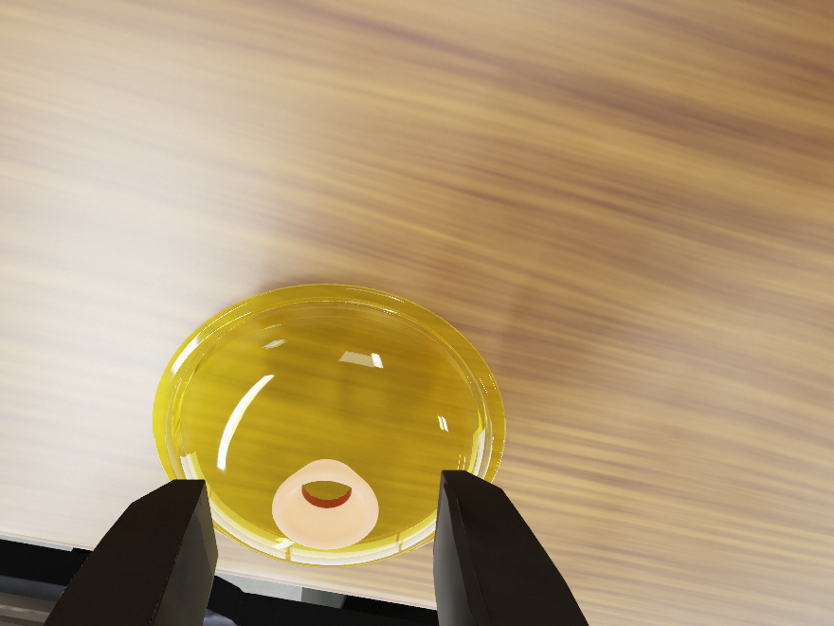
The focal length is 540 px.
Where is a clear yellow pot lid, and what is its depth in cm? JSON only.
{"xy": [377, 422], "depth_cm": 11.8}
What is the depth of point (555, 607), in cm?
7.7
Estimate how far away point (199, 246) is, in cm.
11.5
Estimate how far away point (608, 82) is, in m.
0.099
